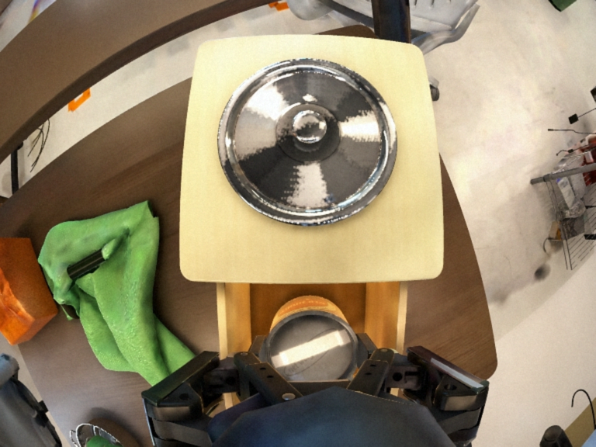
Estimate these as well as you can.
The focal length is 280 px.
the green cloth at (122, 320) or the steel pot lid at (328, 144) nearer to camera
steel pot lid
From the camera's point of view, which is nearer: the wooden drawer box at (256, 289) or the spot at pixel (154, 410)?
spot at pixel (154, 410)
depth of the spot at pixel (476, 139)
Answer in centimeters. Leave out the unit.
99.0
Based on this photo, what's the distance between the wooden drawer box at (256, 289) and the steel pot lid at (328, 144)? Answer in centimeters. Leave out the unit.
14.6
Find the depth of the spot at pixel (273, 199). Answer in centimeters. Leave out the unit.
14.5
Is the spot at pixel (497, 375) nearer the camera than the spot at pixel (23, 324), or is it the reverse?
spot at pixel (23, 324)
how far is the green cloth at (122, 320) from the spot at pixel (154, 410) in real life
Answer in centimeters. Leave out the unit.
17.8
